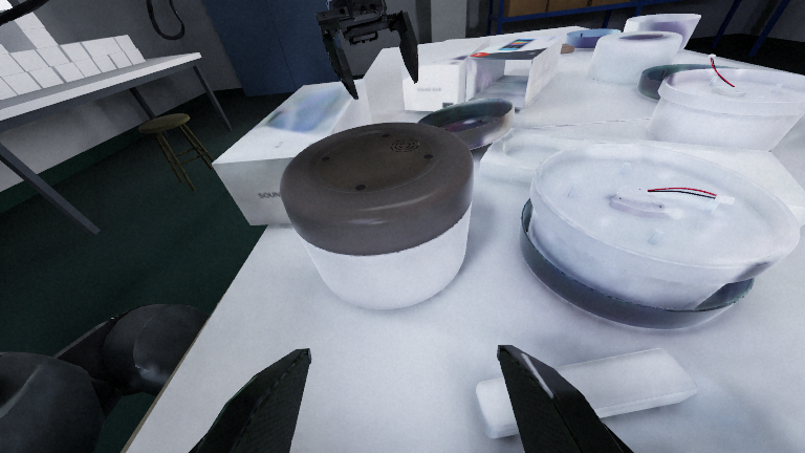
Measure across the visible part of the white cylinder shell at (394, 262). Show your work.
True span: about 13.4 cm
Opposite edges: (320, 275), (465, 250)
Span in pixels = sqrt((465 - 320)^2 + (275 - 250)^2) = 147 px
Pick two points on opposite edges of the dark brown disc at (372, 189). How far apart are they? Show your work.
True span: about 14.6 cm
Opposite edges: (284, 204), (473, 173)
Span in pixels = sqrt((473 - 284)^2 + (204 - 173)^2) = 192 px
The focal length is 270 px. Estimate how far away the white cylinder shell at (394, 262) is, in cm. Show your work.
Depth = focal length * true span / span in pixels = 270 * 13.4 / 147 = 24.6 cm
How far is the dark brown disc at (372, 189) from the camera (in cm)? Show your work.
Depth = focal length * true span / span in pixels = 270 * 14.6 / 192 = 20.5 cm
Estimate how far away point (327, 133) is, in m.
0.35
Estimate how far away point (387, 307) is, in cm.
24.6
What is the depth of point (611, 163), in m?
0.28
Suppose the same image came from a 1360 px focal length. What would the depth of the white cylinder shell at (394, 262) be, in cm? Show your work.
Depth = focal length * true span / span in pixels = 1360 * 13.4 / 147 = 124.0 cm
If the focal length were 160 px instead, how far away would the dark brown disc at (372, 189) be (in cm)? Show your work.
Depth = focal length * true span / span in pixels = 160 * 14.6 / 192 = 12.2 cm
